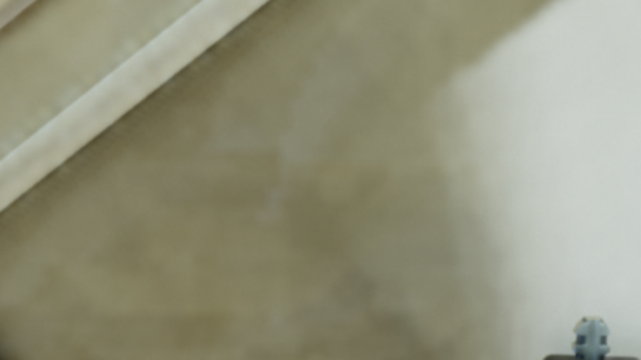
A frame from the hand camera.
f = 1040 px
In terms of distance to the camera, between point 159,323 and the keys near 584,346 the larger belongs to point 159,323.
The camera depth at point 380,71 is 18.0 centimeters.
The camera depth at point 619,328 is 18.7 centimeters.
The z-distance from the camera to point 475,109 is 18.0 centimeters.
Going straight from the keys near 584,346 to point 619,328 covers 3.2 centimeters.
